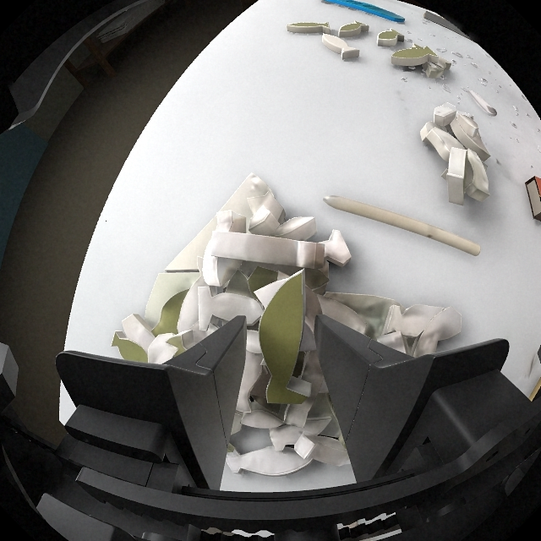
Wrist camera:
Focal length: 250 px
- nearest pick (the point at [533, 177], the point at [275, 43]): The point at [533, 177]
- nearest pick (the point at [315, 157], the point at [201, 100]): The point at [315, 157]
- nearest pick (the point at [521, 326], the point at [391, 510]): The point at [391, 510]
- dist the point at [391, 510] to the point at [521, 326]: 207 millimeters
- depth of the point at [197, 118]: 194 millimeters
